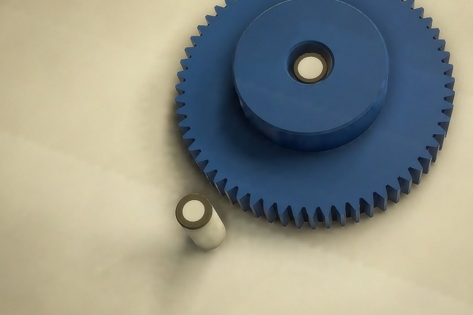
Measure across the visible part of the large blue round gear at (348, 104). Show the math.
Physical span ≈ 6.3 cm
Edges: (180, 63), (447, 129)
Span in the image = √((447 - 180)² + (129 - 63)²) = 275 px
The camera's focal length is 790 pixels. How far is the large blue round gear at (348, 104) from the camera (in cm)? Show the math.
Distance from the camera = focal length × physical span / span in the image = 790 × 6.3 / 275 = 18.1 cm
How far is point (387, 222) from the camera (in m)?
0.17
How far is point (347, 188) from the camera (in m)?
0.17
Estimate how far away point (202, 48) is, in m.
0.18
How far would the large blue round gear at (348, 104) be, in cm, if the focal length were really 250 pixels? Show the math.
Distance from the camera = focal length × physical span / span in the image = 250 × 6.3 / 275 = 5.7 cm
